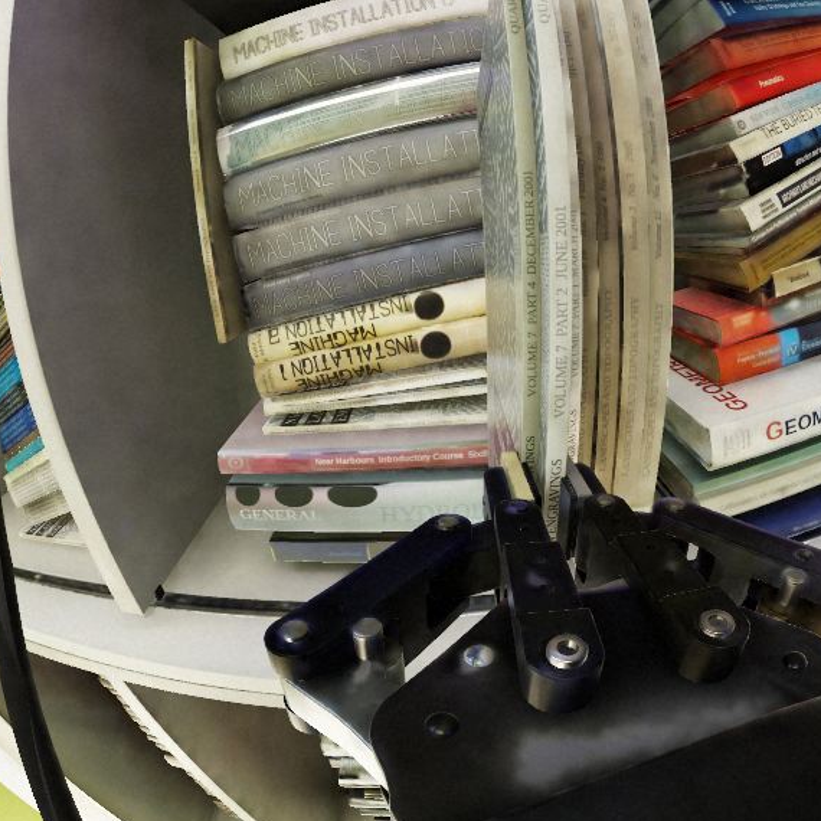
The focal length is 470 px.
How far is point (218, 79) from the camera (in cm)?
31.4
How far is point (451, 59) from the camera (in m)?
0.299
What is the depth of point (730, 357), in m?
0.364
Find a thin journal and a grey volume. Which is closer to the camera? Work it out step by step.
Thin journal: pixel (519, 316), depth ~ 14.3 cm
Grey volume: pixel (431, 209), depth ~ 33.4 cm
Comparison: 14.3 < 33.4
Answer: thin journal
